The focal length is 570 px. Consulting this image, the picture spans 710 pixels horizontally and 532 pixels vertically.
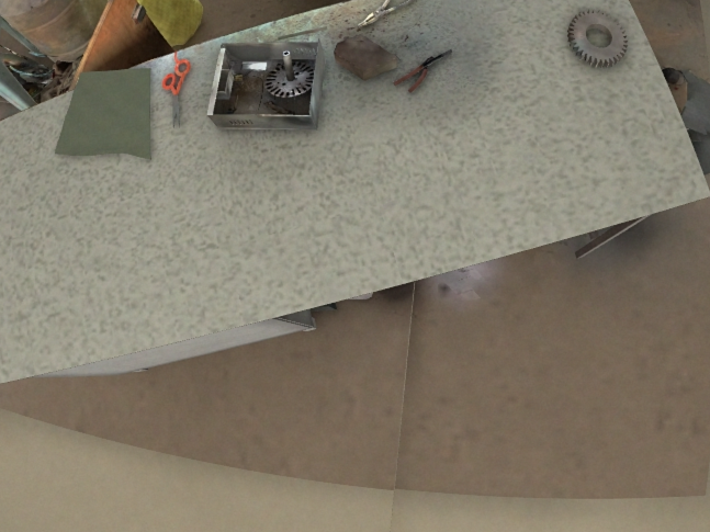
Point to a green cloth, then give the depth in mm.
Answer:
(99,128), 1164 mm

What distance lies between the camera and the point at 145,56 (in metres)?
1.502

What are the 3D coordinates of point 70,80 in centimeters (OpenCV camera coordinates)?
(-115.3, -71.2, 202.3)

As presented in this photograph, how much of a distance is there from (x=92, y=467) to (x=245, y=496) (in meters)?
0.583

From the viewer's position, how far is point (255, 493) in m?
1.765

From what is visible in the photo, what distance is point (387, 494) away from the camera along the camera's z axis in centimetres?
172.1

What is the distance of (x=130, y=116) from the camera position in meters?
1.159

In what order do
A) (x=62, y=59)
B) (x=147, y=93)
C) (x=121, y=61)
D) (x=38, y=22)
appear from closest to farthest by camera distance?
(x=147, y=93)
(x=121, y=61)
(x=38, y=22)
(x=62, y=59)

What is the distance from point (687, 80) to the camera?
1792 millimetres

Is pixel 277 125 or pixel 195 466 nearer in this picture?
pixel 277 125

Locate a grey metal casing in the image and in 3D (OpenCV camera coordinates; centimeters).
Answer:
[224, 104], at (-27.5, -32.9, 113.7)

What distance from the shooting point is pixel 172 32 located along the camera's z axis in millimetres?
1915

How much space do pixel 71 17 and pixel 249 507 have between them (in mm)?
1814

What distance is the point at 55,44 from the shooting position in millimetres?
1879

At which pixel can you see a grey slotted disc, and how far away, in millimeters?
(289, 71), 1070 millimeters

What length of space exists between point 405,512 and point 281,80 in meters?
1.356

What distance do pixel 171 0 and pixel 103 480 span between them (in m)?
1.685

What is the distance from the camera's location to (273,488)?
5.778 feet

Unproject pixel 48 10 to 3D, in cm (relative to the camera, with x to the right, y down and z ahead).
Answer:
(-110.7, -86.8, 169.3)

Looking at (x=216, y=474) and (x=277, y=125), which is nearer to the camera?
(x=277, y=125)

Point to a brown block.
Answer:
[350,58]
